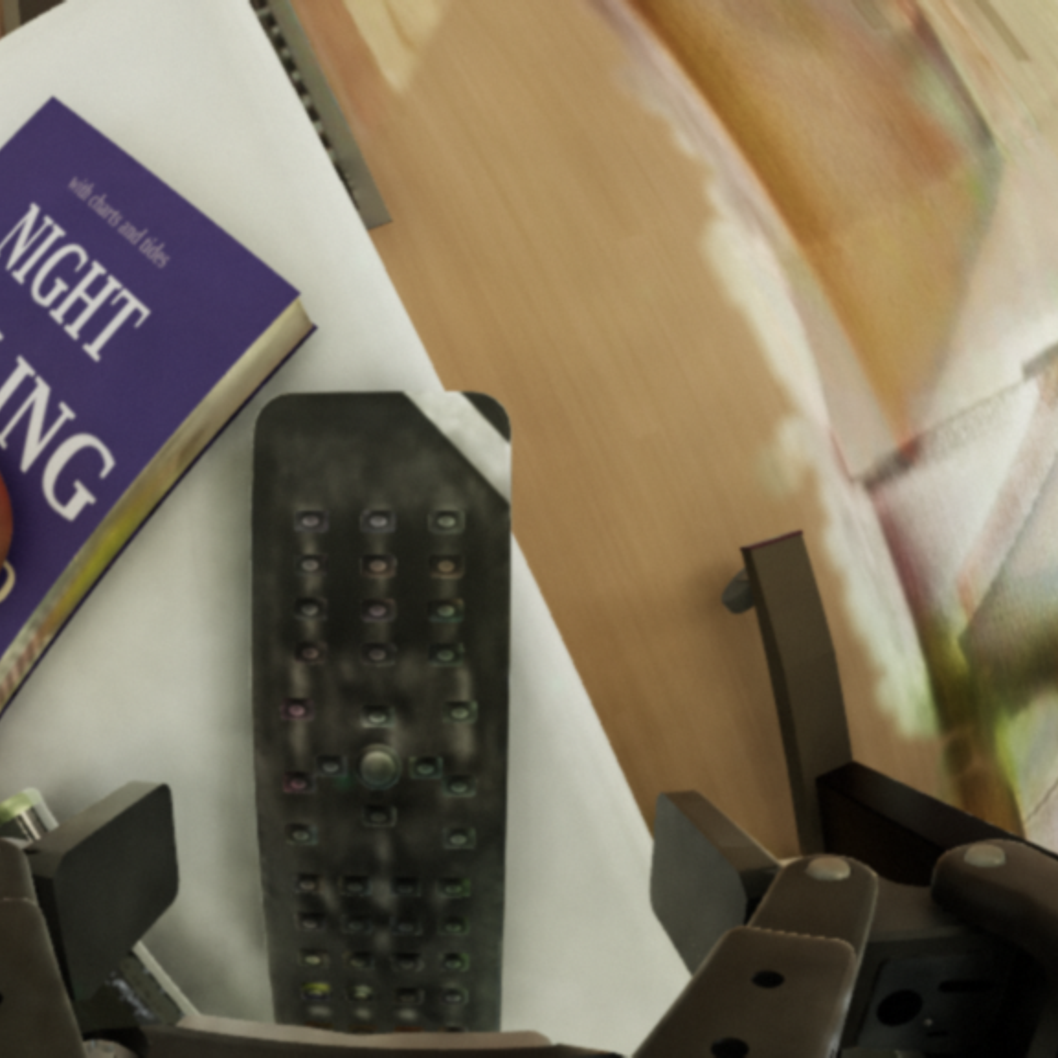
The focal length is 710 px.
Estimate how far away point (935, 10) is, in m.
0.870
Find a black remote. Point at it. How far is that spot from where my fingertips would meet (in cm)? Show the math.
Where the fingertips would meet: at (412, 831), depth ≈ 11.8 cm
Black remote: at (425, 838), depth ≈ 14.1 cm
Ahead = object depth - fingertip depth = 14.1 - 11.8 = 2.3 cm
Right of the fingertips ≈ 0.1 cm
Down from the fingertips ≈ 1.2 cm
Straight-line distance = sqrt(ahead^2 + right^2 + down^2) = sqrt(2.3^2 + 0.1^2 + 1.2^2) = 2.6 cm
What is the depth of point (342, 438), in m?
0.144
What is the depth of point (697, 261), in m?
0.821
